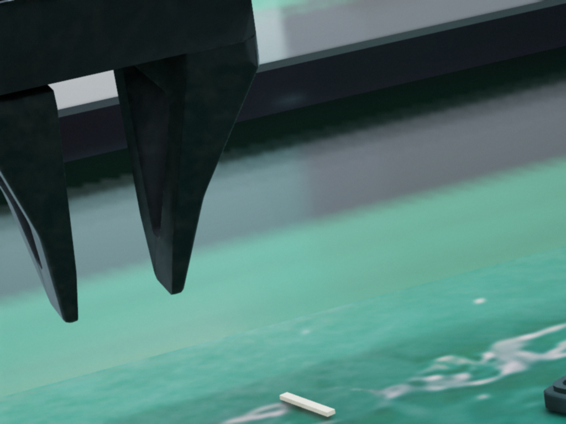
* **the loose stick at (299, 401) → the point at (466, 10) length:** 23 inches
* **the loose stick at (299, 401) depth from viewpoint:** 22 inches
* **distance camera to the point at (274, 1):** 49 inches
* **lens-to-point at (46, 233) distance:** 19 inches
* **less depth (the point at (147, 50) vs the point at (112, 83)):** The point at (147, 50)
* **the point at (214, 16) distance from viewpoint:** 19 inches
